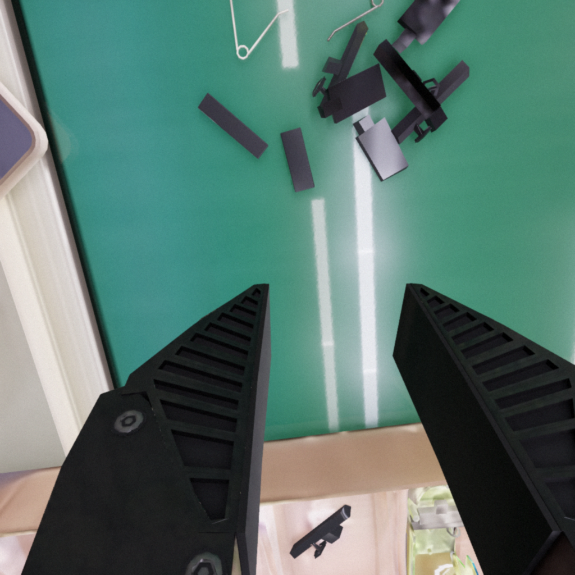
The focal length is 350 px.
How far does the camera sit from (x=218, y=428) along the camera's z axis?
6.0 cm

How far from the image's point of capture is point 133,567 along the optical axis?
42mm

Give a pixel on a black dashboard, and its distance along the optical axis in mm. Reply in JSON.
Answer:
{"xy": [420, 100], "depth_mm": 165}

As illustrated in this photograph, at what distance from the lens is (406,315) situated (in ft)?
0.330

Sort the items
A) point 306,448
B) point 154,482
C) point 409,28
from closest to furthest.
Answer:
point 154,482 < point 409,28 < point 306,448

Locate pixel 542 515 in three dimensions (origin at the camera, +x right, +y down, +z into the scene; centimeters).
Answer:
(3.4, 3.1, 4.7)

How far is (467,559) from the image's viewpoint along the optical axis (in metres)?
0.243

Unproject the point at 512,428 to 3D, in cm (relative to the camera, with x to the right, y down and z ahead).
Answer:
(3.9, 2.4, 6.0)

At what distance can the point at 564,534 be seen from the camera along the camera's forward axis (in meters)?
0.045

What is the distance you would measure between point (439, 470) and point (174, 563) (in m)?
0.190

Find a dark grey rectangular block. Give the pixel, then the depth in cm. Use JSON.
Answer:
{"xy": [388, 153], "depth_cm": 18.5}

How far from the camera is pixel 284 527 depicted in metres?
0.239

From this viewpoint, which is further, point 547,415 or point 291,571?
point 291,571

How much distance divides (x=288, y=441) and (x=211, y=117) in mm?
197

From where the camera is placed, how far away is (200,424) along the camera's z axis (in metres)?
0.061

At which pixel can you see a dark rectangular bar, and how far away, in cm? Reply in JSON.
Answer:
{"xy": [294, 163], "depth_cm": 18.6}

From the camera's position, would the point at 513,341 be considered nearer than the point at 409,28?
Yes

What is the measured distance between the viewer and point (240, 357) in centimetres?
7.4
